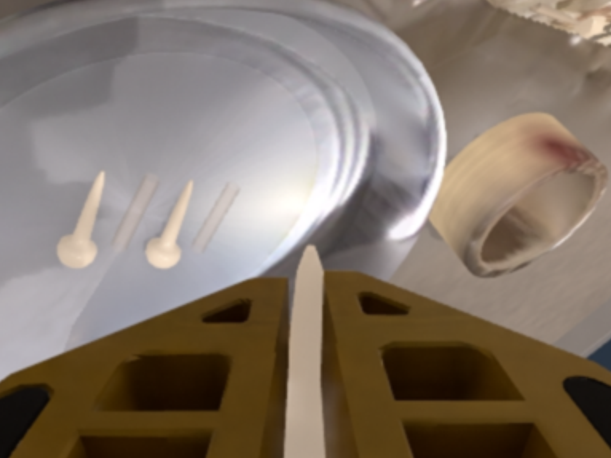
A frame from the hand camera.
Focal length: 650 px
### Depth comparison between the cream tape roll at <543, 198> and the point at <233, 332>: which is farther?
cream tape roll at <543, 198>

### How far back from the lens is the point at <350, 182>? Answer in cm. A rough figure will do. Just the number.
32

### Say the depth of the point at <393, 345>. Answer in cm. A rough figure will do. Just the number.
7

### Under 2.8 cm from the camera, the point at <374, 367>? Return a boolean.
false

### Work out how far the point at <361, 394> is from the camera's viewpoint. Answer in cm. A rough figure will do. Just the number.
6

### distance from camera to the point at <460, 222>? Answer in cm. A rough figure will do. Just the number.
36

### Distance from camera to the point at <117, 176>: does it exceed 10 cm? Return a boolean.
true

